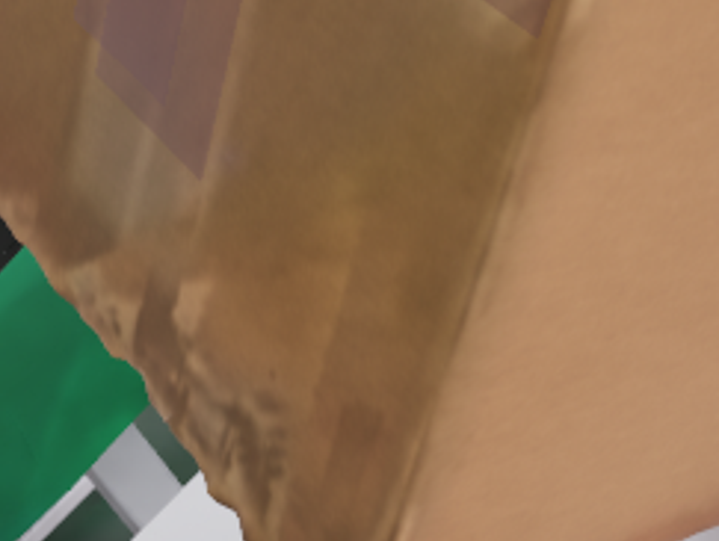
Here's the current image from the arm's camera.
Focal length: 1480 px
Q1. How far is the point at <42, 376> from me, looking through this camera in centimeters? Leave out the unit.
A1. 148.9

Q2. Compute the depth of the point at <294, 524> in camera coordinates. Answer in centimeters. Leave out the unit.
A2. 31.7

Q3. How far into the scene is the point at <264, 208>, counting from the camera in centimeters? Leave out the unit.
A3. 31.3

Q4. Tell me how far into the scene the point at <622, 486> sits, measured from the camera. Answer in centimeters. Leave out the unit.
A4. 33.4

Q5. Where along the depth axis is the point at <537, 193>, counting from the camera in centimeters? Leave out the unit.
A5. 25.8

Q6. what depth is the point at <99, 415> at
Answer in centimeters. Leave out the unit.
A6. 152.0

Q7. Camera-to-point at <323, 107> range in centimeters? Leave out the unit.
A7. 29.2

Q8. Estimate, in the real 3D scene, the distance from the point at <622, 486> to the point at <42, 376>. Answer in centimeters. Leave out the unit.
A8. 121.4

